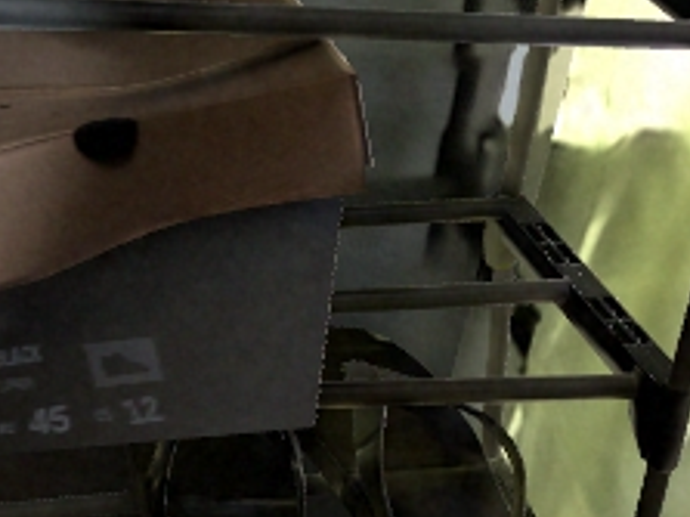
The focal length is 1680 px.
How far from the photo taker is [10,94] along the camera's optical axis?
63.1 centimetres

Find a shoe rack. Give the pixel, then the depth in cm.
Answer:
(620, 345), 79.1 cm

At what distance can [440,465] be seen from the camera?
95.2 cm

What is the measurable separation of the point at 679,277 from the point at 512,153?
22.6 cm

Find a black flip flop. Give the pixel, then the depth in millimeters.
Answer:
(224,493), 900 millimeters

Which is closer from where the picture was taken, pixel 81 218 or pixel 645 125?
pixel 81 218

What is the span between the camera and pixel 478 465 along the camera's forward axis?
3.142ft

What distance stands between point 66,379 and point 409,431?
0.371m

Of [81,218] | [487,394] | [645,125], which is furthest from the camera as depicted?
[645,125]

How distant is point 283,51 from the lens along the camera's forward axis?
64.2cm

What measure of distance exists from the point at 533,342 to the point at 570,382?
35.7 cm

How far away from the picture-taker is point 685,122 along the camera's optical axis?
105.5cm

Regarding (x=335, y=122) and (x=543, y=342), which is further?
(x=543, y=342)

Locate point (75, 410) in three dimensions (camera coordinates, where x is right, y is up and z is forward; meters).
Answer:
(-0.103, -0.058, 0.648)

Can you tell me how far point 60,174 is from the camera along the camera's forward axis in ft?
1.943

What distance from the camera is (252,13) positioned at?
0.624 meters

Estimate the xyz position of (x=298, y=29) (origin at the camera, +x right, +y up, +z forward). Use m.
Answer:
(-0.017, 0.085, 0.631)

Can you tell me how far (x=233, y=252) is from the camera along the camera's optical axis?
63.7 cm
